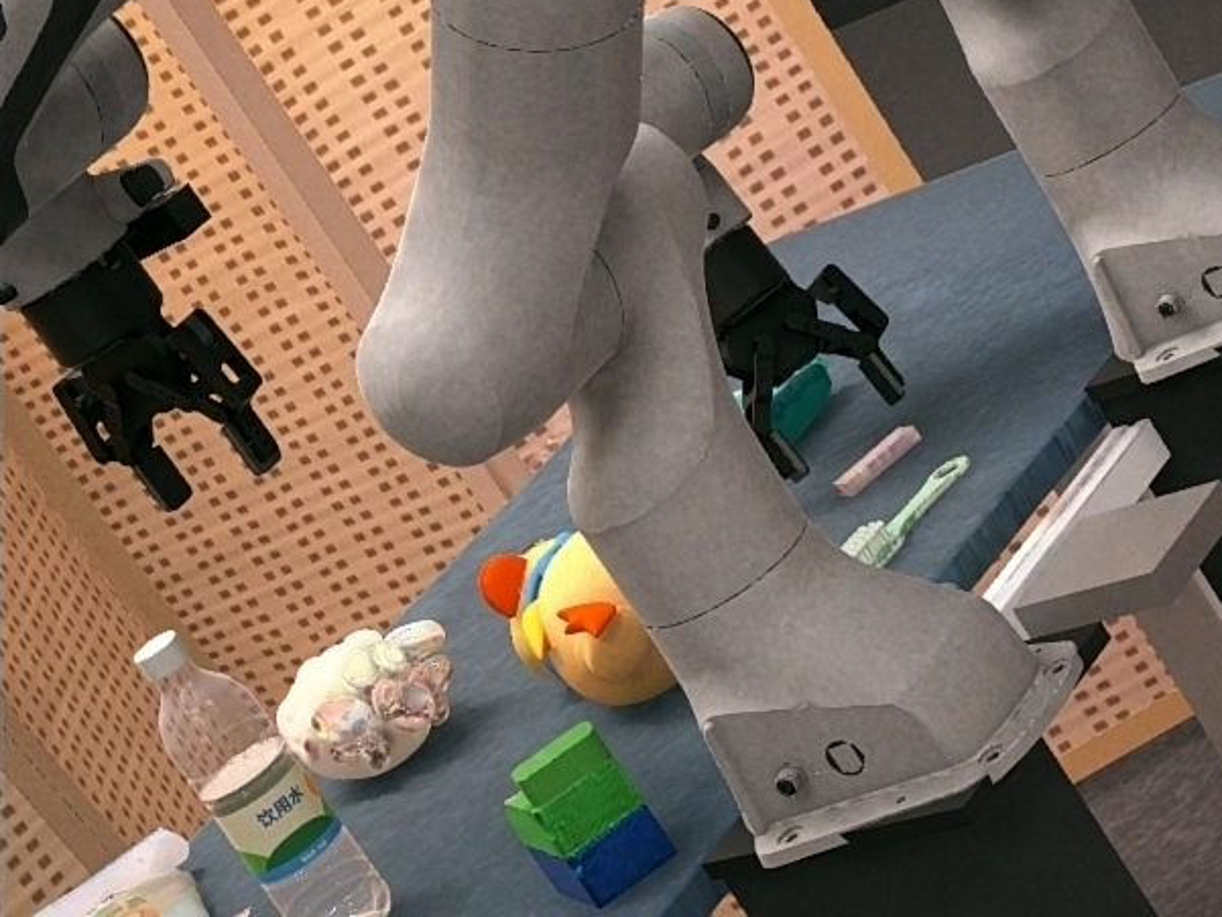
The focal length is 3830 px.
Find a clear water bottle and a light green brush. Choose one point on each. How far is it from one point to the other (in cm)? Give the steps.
Clear water bottle: at (222, 732), depth ≈ 234.7 cm
Light green brush: at (879, 541), depth ≈ 246.6 cm
Difference in the image plane ≈ 42.1 cm
Depth difference = 246.6 − 234.7 = 11.9 cm
Total distance = √(difference in the image plane² + depth difference²) = √(42.1² + 11.9²) = 43.7 cm
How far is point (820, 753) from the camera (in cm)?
210.0
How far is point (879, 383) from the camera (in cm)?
265.6
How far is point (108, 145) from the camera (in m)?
2.196
